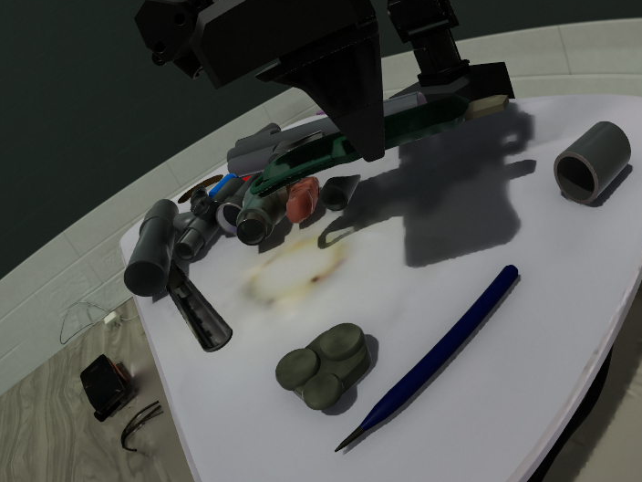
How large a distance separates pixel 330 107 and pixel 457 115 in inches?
2.87

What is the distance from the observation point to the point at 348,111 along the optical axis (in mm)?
181

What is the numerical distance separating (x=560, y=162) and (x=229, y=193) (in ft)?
0.983

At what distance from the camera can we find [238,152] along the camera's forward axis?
21.07 inches

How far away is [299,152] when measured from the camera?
23.0 cm

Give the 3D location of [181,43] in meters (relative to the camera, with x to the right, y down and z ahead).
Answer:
(-0.064, -0.095, 0.158)

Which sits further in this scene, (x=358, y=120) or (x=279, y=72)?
(x=358, y=120)

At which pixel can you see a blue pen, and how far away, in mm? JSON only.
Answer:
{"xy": [495, 287], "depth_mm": 154}

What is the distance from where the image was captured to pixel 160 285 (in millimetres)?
307

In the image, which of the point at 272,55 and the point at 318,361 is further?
the point at 318,361

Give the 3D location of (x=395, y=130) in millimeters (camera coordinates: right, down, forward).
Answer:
(43, -62, 207)

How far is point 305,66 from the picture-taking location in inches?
6.46

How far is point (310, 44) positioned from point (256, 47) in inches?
1.67

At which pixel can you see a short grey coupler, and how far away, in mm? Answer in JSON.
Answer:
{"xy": [596, 158], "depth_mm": 162}

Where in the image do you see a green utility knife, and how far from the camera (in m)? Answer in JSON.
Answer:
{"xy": [445, 110], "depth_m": 0.196}

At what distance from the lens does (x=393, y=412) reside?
0.131m

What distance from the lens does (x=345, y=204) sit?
0.296m

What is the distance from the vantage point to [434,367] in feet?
0.451

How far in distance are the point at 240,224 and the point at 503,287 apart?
0.191 m

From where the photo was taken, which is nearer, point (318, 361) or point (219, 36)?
point (219, 36)
